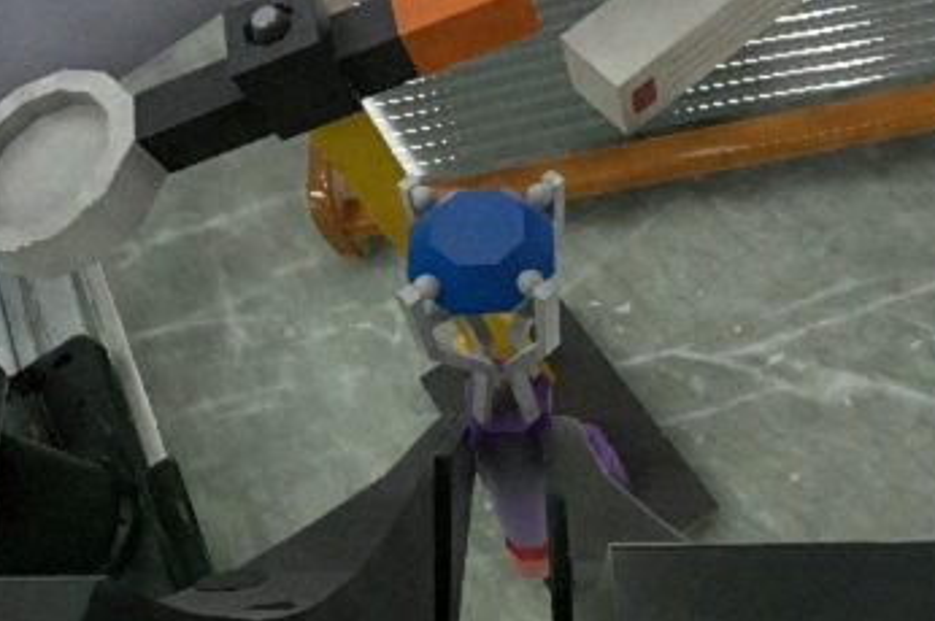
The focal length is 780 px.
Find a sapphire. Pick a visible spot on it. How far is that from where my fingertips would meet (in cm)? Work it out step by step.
Where the fingertips would meet: at (512, 406), depth ≈ 14.3 cm
Sapphire: at (447, 241), depth ≈ 9.1 cm
Forward = object depth - fingertip depth = 9.1 - 14.3 = -5.2 cm
Right of the fingertips ≈ -0.6 cm
Down from the fingertips ≈ -2.1 cm
Total distance = sqrt(forward^2 + right^2 + down^2) = sqrt((-5.2)^2 + (-0.6)^2 + (-2.1)^2) = 5.6 cm
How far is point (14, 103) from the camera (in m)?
0.182
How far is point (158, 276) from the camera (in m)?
0.410
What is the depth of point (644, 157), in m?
0.331
